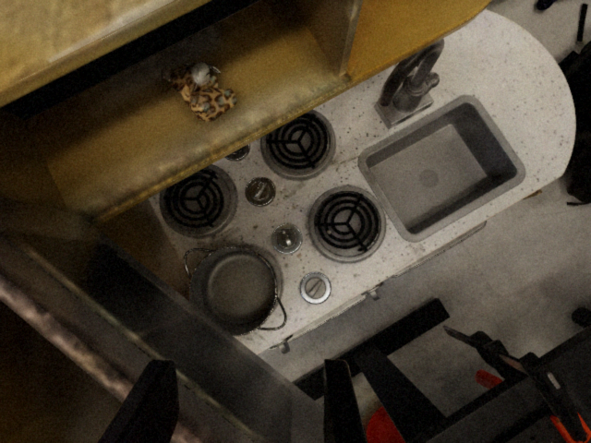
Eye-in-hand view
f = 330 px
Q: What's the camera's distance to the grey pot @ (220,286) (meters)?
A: 0.531 m
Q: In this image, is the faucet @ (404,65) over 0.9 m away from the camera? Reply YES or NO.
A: NO
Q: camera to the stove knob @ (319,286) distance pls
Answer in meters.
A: 0.529 m
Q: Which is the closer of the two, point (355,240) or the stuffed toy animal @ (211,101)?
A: The stuffed toy animal @ (211,101)
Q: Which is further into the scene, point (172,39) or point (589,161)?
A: Point (589,161)
